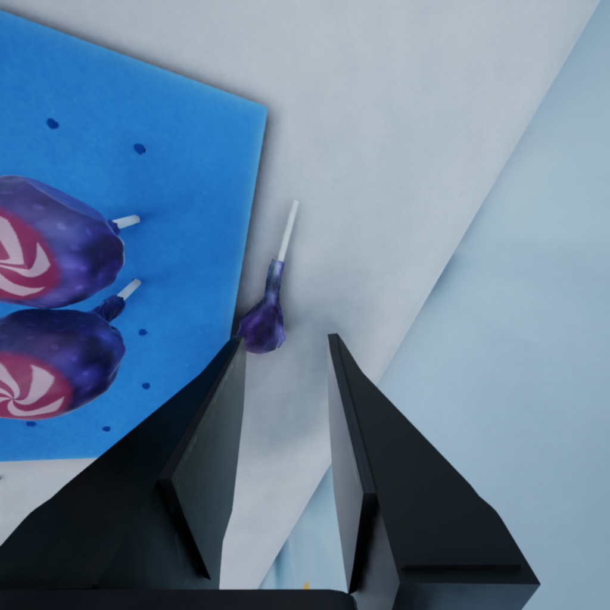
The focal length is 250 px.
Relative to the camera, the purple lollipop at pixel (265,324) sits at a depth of 12.6 centimeters.
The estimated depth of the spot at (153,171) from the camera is 9.9 centimeters.
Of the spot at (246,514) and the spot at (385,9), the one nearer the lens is the spot at (385,9).
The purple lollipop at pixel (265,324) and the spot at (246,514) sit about 20.5 centimeters from each other.
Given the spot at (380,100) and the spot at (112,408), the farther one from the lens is the spot at (112,408).
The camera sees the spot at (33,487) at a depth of 16.2 centimeters.
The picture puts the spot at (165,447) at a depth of 6.1 centimeters.
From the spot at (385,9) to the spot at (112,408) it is 22.7 centimeters.
